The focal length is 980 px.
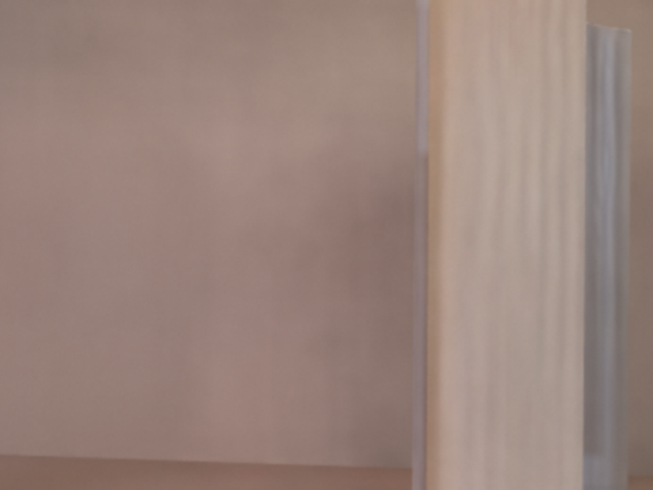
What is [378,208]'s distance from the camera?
21.42 inches

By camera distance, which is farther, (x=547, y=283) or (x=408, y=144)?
(x=408, y=144)

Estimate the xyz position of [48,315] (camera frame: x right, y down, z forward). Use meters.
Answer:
(-0.162, 0.041, 0.569)

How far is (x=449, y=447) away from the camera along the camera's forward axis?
0.324m

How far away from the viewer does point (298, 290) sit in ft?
1.805

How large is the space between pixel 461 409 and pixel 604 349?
4.01 inches

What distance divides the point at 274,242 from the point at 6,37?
199 mm

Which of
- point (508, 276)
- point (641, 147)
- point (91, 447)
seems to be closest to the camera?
point (508, 276)

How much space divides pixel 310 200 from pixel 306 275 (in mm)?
42

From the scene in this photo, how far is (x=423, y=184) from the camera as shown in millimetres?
328

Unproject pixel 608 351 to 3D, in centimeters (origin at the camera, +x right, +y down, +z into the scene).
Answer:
(11.6, 4.4, 39.9)

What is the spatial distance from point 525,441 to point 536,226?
0.072 metres

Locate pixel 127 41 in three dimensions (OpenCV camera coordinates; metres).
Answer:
(-0.114, -0.117, 0.562)

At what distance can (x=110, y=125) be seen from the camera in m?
0.564

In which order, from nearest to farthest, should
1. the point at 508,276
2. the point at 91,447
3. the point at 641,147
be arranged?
the point at 508,276 → the point at 641,147 → the point at 91,447

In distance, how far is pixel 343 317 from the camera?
0.547 meters

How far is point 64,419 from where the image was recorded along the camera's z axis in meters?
0.568

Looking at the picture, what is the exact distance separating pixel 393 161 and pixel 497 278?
227 millimetres

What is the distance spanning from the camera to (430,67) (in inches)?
12.70

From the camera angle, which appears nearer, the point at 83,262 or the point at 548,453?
the point at 548,453

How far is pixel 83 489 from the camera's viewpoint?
1.624ft

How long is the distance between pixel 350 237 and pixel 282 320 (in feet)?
0.199
